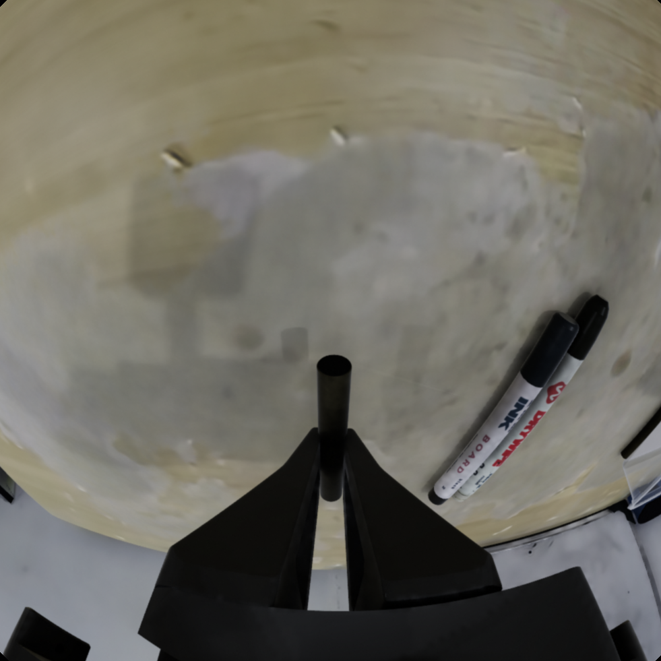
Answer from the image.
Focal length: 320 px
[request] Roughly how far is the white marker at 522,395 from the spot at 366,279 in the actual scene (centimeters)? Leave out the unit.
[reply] 9.1
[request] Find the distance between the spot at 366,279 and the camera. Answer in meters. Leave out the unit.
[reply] 0.113
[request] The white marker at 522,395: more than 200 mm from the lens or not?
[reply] nope
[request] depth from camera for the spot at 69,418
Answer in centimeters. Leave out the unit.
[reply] 16.8
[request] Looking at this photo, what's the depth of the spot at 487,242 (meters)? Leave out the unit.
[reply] 0.103
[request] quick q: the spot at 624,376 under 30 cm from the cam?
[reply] yep
